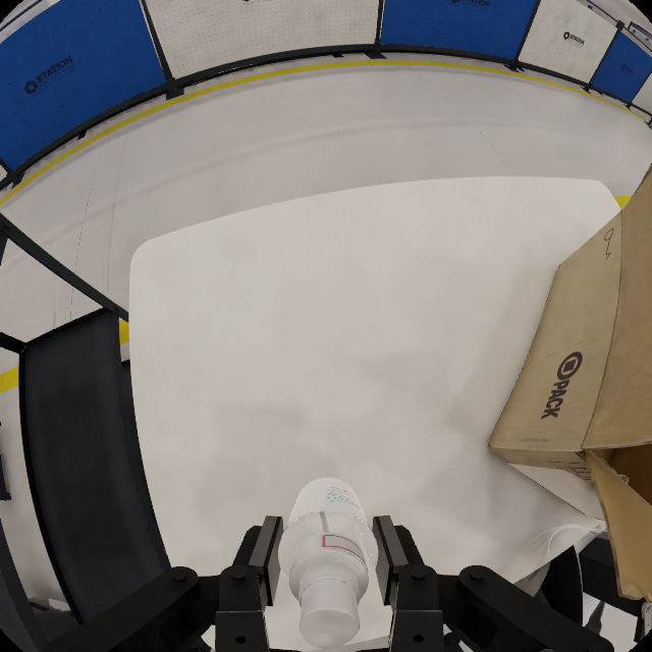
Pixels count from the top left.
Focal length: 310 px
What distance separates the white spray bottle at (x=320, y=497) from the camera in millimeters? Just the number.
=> 126
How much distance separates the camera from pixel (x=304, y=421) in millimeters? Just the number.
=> 317
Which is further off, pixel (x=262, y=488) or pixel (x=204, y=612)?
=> pixel (x=262, y=488)
